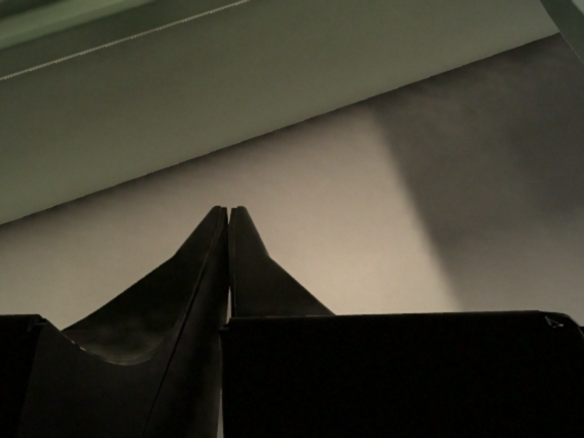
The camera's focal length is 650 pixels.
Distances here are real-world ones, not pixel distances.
| direct distance the point at (150, 87)–the point at (89, 329) | 77mm |
| range delta the point at (279, 223) minus the point at (21, 395) | 170mm |
| the point at (89, 329) z-depth | 77mm |
